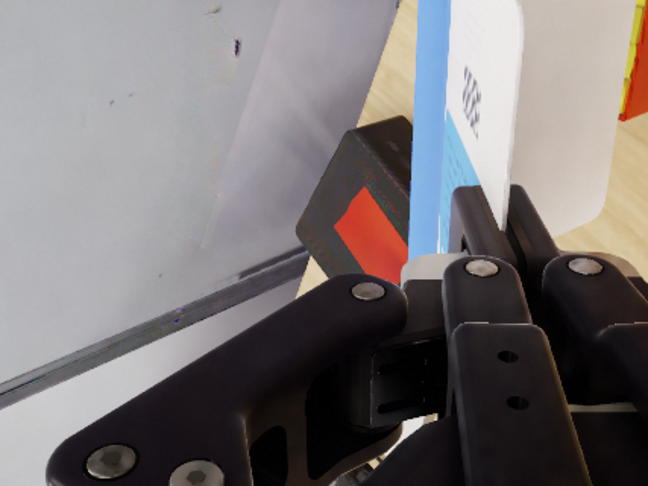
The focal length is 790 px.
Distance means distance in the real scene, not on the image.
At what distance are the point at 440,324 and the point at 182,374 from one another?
0.041 meters

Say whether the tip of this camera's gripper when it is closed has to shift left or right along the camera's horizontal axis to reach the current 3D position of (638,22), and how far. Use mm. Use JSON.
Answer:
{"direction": "right", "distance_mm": 83}

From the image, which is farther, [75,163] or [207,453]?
[75,163]

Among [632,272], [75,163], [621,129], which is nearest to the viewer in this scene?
[632,272]

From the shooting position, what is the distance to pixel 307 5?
1130 mm

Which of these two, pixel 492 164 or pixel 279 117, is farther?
pixel 279 117

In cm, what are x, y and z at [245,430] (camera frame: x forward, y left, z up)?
(9.4, 0.9, -2.2)

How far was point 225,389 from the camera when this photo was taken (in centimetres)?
9.8

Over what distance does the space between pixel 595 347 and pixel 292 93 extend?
1132 mm

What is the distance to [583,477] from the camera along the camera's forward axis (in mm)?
78

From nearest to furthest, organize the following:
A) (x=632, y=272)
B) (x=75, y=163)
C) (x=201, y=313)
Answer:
(x=632, y=272) → (x=75, y=163) → (x=201, y=313)

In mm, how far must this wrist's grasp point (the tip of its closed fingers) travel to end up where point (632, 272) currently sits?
40

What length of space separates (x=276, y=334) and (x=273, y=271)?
51.91 inches

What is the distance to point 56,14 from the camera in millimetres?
881

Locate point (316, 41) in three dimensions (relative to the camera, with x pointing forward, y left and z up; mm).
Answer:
(1183, 11, 299)

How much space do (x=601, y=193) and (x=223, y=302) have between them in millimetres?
1131

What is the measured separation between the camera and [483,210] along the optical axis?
0.497 ft

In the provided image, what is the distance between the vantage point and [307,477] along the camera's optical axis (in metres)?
0.114

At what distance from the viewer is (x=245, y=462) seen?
0.087 m

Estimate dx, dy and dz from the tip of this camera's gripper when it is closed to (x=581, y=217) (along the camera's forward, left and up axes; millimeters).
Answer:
(117, -59, 5)

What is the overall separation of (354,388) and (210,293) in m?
1.242

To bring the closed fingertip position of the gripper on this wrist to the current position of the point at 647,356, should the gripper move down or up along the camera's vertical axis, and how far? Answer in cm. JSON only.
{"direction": "down", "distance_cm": 1.7}

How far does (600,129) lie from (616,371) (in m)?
0.193

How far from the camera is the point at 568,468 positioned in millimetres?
79

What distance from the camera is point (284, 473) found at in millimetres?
110

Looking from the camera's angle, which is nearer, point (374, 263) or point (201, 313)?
point (374, 263)

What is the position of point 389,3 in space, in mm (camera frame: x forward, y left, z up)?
(1245, -102, 374)
